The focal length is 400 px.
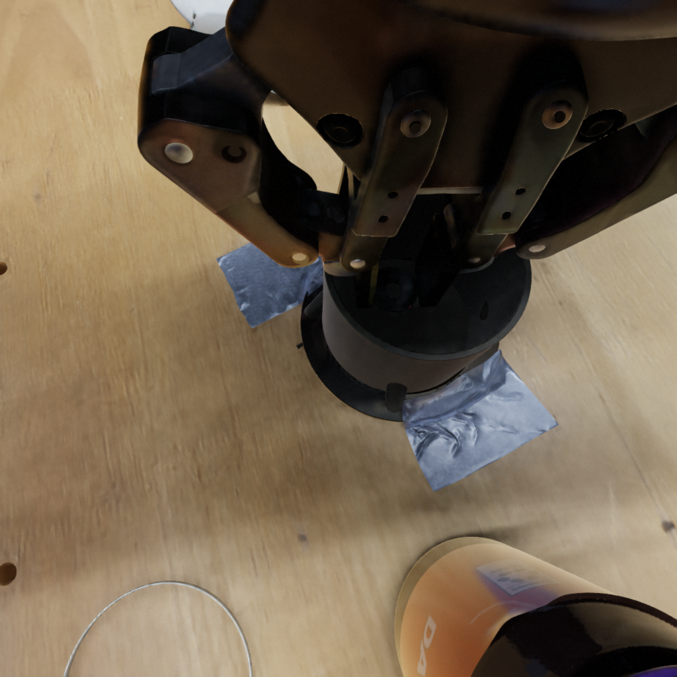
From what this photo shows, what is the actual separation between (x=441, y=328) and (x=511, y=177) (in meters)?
0.133

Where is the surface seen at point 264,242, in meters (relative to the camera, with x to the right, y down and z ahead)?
(-0.021, -0.027, 0.110)

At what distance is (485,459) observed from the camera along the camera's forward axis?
0.636 feet

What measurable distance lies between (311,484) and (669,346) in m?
0.201

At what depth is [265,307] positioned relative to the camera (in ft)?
0.718

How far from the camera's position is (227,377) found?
0.207m

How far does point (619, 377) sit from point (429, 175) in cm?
18.0

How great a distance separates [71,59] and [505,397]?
359mm

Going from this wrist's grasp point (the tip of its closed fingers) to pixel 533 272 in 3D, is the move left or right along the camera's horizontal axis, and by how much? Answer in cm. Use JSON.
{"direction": "right", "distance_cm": 8.7}

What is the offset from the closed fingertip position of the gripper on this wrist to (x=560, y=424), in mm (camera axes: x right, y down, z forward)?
(87, 65, 27)

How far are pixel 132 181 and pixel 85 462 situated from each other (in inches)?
6.51

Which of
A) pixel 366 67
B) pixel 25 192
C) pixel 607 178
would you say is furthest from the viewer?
pixel 25 192

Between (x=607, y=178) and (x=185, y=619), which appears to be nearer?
(x=607, y=178)

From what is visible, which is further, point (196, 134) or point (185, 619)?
point (185, 619)

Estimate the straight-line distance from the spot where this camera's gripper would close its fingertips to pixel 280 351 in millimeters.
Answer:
73

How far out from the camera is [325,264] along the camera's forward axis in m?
0.134

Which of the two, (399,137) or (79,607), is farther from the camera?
(79,607)

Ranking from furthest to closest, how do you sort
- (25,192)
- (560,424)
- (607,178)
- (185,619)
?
(25,192)
(560,424)
(185,619)
(607,178)

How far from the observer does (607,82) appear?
0.072m

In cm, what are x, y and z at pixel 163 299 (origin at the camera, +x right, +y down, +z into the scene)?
(-9.7, -2.1, 22.1)

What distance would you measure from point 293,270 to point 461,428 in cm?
12.3

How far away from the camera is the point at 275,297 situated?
221 mm

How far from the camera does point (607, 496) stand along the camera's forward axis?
0.619 ft

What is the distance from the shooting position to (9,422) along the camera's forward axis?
200mm

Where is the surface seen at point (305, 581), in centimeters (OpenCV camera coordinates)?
(-1.5, 10.9, 17.8)

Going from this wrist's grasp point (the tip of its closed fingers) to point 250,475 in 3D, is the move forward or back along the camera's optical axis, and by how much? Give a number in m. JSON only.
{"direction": "forward", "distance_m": 0.020}

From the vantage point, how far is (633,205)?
102mm
